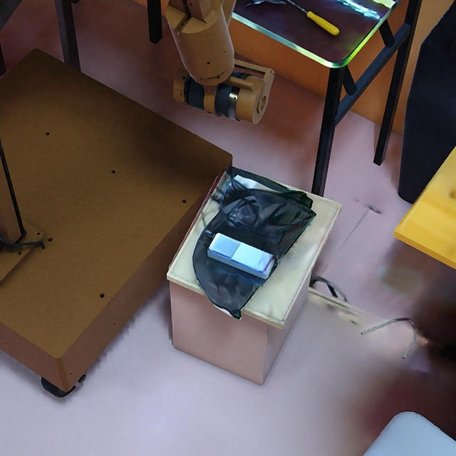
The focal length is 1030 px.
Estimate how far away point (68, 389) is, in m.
2.141
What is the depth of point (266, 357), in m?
2.238
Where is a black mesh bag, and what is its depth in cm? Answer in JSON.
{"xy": [272, 216], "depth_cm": 210.7}
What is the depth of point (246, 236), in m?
2.083
